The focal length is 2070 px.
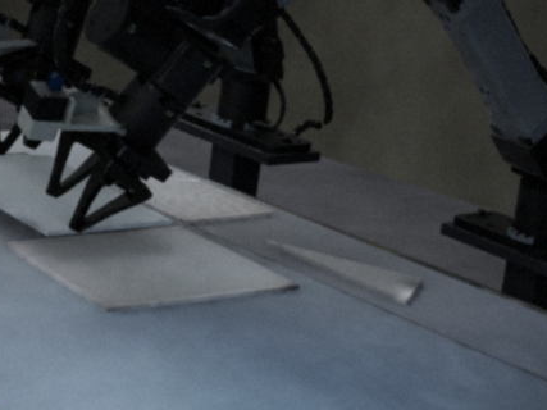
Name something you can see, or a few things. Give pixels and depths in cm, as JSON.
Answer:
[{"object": "light square scrap", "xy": [135, 272], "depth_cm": 188.9}, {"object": "offcut", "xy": [358, 273], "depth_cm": 204.3}]

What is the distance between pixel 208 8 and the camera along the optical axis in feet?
6.137

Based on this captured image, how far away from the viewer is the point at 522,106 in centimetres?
211.0

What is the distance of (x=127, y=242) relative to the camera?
6.490ft

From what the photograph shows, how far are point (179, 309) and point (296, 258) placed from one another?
0.293 m

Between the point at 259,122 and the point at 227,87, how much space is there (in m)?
0.058

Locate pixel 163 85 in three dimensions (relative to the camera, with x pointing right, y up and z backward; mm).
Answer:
(-100, 108, -1871)

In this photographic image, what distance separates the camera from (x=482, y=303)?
2.017 metres

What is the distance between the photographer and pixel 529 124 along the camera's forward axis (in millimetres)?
2118

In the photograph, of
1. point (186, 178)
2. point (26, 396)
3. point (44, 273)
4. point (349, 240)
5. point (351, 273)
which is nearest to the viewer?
point (26, 396)

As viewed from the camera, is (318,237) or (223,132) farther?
(223,132)

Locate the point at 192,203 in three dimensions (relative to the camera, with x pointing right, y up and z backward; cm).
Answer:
(-8.7, 0.2, -222.2)

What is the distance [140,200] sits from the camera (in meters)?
1.905

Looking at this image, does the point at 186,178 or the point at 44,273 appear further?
the point at 186,178

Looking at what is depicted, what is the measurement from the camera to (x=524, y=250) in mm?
2187

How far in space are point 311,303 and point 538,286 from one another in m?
0.404

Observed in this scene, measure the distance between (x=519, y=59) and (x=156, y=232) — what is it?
407mm

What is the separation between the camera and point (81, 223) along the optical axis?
1.905m
